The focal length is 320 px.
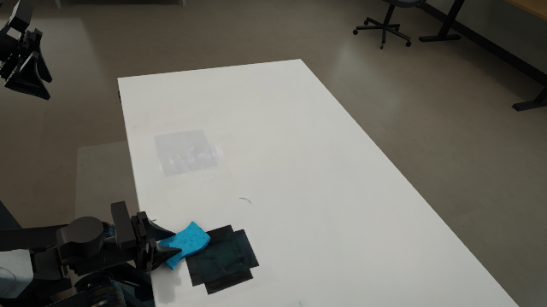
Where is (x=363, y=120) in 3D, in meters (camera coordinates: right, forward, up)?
(0.692, 2.447, 0.252)

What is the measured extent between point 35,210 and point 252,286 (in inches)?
56.32

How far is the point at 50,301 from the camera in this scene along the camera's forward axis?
128.5 cm

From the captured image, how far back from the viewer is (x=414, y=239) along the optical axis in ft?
2.80

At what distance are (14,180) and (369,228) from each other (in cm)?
183.1

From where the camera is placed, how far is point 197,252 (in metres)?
0.75

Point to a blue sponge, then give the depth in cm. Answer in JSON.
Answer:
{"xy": [190, 245], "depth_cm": 74.8}

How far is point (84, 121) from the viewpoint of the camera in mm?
2064

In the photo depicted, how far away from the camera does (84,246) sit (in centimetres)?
55.2

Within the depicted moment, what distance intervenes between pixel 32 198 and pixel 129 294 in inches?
39.78

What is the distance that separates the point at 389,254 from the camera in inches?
31.97

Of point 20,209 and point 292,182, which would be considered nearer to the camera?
point 292,182

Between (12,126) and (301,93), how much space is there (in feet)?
6.05

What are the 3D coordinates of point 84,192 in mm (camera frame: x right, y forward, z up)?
(-1003, 1691, -206)

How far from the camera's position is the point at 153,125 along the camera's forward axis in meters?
1.04

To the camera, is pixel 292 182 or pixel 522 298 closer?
pixel 292 182

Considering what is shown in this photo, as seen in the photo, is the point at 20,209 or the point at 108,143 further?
the point at 108,143

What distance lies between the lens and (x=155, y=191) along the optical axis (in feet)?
2.82
